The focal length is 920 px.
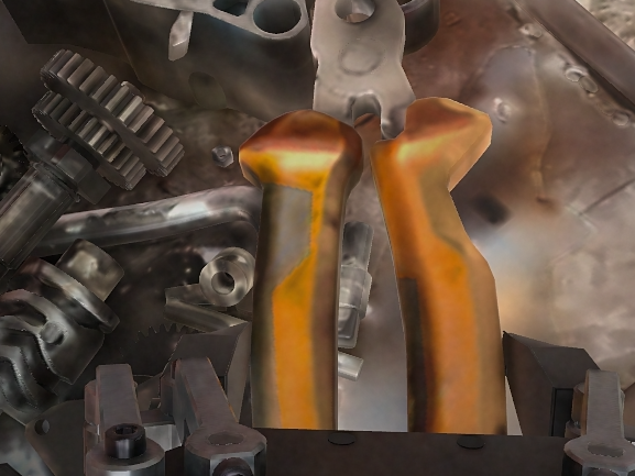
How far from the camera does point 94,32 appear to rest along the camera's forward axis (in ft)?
1.32

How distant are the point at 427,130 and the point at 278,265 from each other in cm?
5.7

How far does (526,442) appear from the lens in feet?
0.47

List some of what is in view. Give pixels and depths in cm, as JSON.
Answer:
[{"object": "steel gear shaft", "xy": [120, 153], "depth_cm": 34.7}, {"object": "orange handled pliers", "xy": [318, 145], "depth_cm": 25.4}, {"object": "metal shift drum", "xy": [68, 308], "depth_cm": 32.6}]

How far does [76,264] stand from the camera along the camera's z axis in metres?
0.34

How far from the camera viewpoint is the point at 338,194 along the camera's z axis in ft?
0.81

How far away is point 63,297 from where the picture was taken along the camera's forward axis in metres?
0.33

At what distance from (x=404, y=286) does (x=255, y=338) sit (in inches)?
1.56

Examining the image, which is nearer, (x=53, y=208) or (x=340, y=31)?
(x=340, y=31)

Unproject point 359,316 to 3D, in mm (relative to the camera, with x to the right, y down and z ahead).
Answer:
(15, 29, 339)

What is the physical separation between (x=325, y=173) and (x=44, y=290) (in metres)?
0.13

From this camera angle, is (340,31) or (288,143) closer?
(288,143)

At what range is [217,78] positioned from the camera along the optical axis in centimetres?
37.8

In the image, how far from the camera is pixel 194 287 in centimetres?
35.0

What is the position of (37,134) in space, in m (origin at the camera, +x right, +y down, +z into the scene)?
(-0.105, -0.039, 0.350)

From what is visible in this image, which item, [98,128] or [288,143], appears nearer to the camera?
[288,143]

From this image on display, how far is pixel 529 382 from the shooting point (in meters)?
0.20

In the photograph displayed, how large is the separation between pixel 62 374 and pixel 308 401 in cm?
13.4
